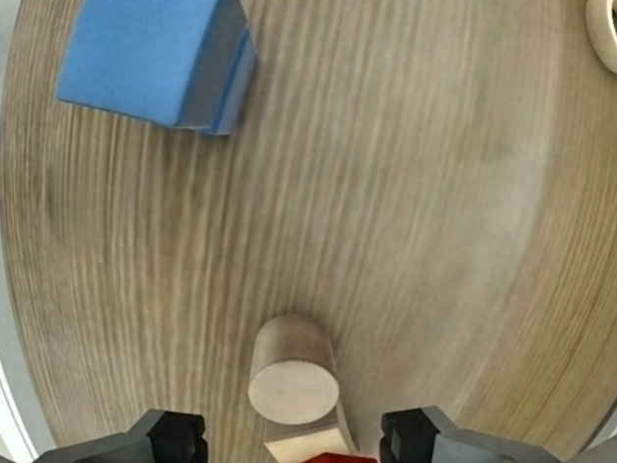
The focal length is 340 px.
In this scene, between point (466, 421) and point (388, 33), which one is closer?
point (388, 33)

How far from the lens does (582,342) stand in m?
0.140

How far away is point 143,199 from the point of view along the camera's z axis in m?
0.107

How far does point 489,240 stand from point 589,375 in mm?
146

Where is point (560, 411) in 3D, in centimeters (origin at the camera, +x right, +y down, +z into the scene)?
(16.7, 11.8, 15.7)

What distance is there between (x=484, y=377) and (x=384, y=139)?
0.122 m

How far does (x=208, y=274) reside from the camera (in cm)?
11.6

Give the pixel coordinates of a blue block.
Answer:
(115,56)

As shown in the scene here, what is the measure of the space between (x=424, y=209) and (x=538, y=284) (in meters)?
0.071

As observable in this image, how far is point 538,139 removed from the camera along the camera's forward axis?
10.9 cm

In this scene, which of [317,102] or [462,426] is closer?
[317,102]

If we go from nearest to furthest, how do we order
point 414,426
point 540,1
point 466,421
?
point 414,426 → point 540,1 → point 466,421

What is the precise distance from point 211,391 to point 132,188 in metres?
0.090

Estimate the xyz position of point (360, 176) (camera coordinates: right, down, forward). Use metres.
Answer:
(0.017, -0.018, 0.109)

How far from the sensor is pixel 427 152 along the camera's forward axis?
108 millimetres

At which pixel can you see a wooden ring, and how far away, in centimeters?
[598, 16], 8.6 centimeters

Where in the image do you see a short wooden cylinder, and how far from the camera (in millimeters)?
(281,377), 95 millimeters

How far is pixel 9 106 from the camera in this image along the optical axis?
0.302ft

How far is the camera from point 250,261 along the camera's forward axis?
115 millimetres

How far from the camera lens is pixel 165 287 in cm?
11.7
